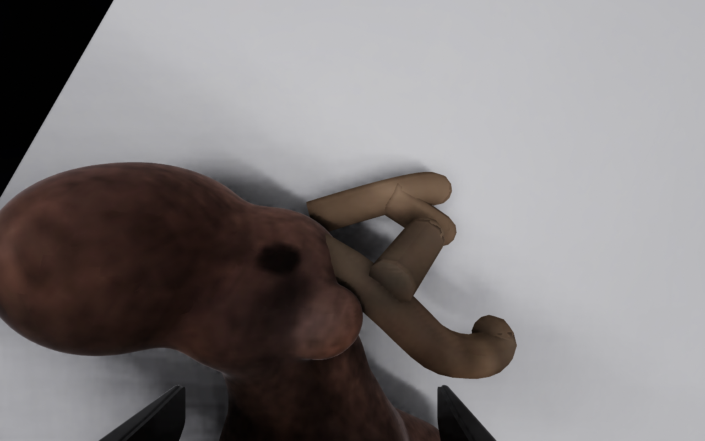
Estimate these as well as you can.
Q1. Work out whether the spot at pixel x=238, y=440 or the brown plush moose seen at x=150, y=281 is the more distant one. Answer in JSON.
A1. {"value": "spot at pixel x=238, y=440"}

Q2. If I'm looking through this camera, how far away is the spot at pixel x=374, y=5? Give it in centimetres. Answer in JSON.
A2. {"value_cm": 11.0}

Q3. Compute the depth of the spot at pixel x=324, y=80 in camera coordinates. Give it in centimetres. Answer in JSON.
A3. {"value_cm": 11.2}

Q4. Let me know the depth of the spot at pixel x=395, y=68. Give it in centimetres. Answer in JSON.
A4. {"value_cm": 11.5}

